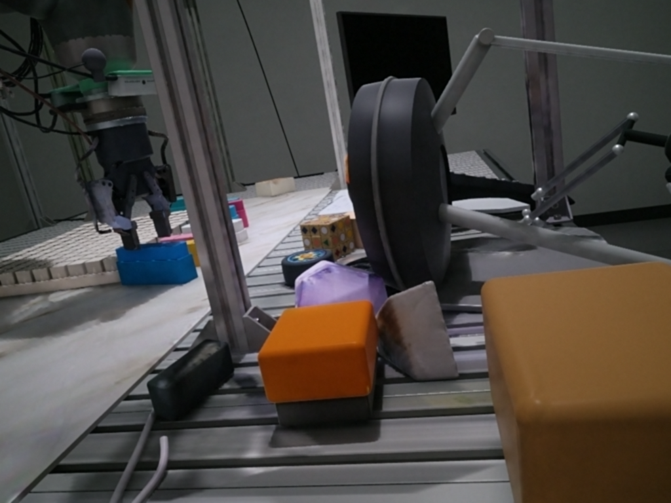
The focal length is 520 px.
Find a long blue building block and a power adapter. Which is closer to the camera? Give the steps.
Long blue building block: at (162, 262), depth ≈ 74.5 cm
Power adapter: at (193, 380), depth ≈ 40.9 cm
Depths: 40.9 < 74.5
Closer: power adapter
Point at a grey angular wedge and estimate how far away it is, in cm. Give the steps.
Pixel: (411, 316)
Edge pixels: (400, 292), (423, 380)
Size in pixels = √((423 − 400)² + (380 − 292)²) = 91 px
Physical size ≈ 6.8 cm
Distance from the camera = focal length × physical size ÷ size in pixels = 520 × 6.8 ÷ 91 = 38.9 cm
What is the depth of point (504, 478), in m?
0.280
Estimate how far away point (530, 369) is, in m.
0.212
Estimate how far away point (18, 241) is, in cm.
150.1
